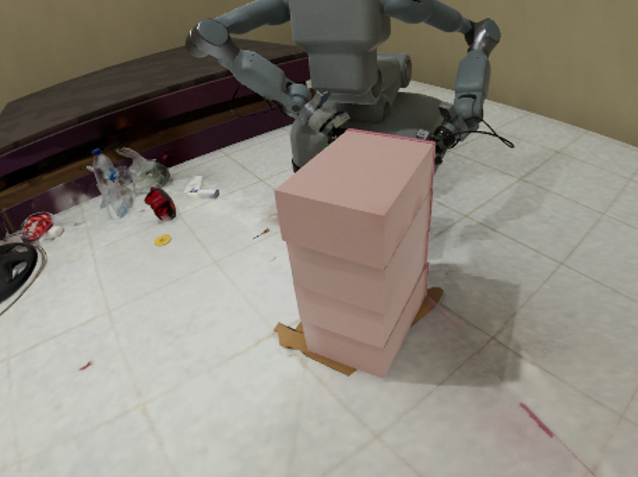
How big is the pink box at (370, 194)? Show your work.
Actual span ≈ 25.1 cm
Edges: (294, 173), (418, 208)
Span in the image = sqrt((418 - 294)^2 + (208 - 173)^2) = 129 px
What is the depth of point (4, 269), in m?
1.146
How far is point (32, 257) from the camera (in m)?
1.259
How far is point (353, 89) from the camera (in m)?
1.301
